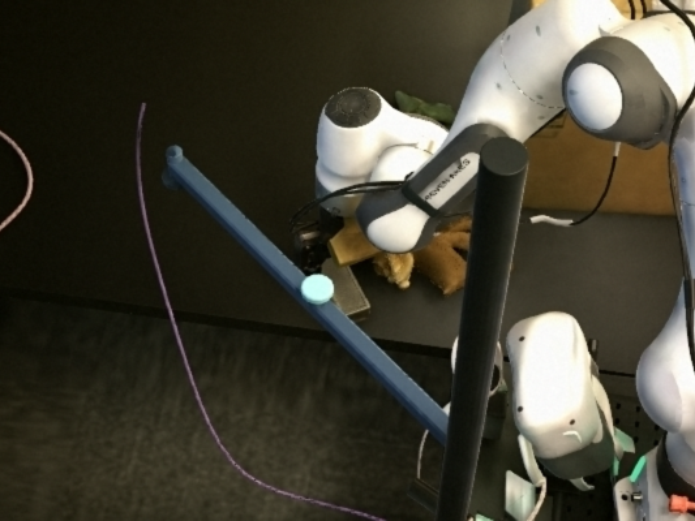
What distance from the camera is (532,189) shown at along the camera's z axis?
205.1cm

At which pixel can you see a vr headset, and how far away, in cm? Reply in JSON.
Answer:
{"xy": [566, 377], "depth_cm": 157.7}

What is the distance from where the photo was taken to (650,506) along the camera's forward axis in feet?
5.255

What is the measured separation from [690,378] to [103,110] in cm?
116.5

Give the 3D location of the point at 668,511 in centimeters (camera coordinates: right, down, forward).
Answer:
(37.9, 29.7, 157.7)

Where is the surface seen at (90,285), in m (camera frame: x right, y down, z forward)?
(-0.379, 0.038, 1.976)

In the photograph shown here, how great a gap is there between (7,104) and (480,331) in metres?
1.331

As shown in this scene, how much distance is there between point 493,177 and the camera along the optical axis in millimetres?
886

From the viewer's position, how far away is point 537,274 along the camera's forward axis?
6.634ft

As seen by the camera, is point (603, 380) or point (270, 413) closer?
point (603, 380)

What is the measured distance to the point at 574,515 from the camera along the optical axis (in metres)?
1.719

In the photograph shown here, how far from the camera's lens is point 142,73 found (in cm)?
222.2

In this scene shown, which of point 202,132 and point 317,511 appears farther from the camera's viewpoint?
point 317,511

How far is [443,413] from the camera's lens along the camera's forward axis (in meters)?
1.296

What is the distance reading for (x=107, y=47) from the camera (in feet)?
7.388

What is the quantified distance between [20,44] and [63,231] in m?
0.402

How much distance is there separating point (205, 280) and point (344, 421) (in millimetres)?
784

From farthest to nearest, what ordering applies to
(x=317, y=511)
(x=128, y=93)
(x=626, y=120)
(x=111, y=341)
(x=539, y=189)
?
1. (x=111, y=341)
2. (x=317, y=511)
3. (x=128, y=93)
4. (x=539, y=189)
5. (x=626, y=120)
